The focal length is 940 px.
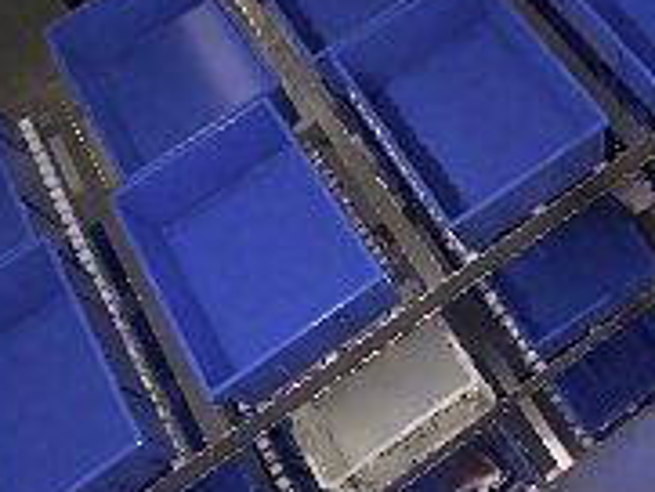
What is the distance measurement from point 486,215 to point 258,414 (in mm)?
564

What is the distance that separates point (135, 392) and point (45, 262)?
0.35m

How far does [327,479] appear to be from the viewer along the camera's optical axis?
2.17 m

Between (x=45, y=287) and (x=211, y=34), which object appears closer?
(x=45, y=287)

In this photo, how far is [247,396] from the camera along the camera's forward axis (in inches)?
71.98

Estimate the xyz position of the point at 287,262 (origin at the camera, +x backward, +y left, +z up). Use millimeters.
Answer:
(-1992, 75, -30)

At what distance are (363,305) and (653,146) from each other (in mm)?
667

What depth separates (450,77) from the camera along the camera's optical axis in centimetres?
202.6

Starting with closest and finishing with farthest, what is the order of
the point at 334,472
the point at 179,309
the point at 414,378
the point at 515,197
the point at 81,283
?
the point at 515,197 < the point at 179,309 < the point at 81,283 < the point at 334,472 < the point at 414,378

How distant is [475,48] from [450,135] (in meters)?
0.22

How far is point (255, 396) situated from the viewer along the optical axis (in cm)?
186.3

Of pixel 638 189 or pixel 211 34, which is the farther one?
pixel 211 34

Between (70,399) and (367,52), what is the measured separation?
0.90m

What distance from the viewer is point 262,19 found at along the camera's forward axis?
2247mm

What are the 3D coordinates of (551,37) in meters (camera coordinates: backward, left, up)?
(-1.965, -0.479, 0.449)

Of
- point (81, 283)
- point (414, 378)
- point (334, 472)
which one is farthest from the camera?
point (414, 378)

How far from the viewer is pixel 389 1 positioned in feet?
7.08

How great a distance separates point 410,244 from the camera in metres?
1.90

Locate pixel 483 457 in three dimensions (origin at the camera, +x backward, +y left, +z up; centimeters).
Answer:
(-278.3, -45.4, -61.4)

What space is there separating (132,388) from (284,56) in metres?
0.78

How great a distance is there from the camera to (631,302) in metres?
2.27

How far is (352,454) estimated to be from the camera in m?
2.39

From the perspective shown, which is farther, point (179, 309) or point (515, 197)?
point (179, 309)
